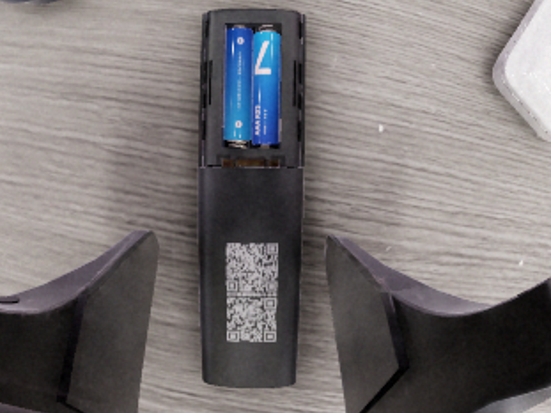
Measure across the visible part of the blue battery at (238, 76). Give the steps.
Actual size: about 4.3 cm
Edge pixels: (237, 141), (240, 26)
Size in the image = sqrt((240 - 237)^2 + (141 - 26)^2) = 115 px
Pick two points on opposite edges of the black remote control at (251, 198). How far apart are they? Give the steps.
Actual size: about 3.8 cm
Edge pixels: (198, 197), (302, 199)
Size in the image = sqrt((302 - 198)^2 + (199 - 197)^2) = 104 px
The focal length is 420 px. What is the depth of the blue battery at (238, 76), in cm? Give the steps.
Distance = focal length * actual size / size in the image = 420 * 4.3 / 115 = 15.7 cm
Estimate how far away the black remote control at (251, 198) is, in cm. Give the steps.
Distance = focal length * actual size / size in the image = 420 * 3.8 / 104 = 15.3 cm
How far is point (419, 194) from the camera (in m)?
0.17
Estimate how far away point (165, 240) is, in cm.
16.8
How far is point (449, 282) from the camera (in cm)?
17.1
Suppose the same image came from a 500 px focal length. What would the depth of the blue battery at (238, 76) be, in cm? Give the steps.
Distance = focal length * actual size / size in the image = 500 * 4.3 / 115 = 18.7 cm
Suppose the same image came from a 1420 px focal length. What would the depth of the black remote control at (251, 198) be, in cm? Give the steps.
Distance = focal length * actual size / size in the image = 1420 * 3.8 / 104 = 51.9 cm
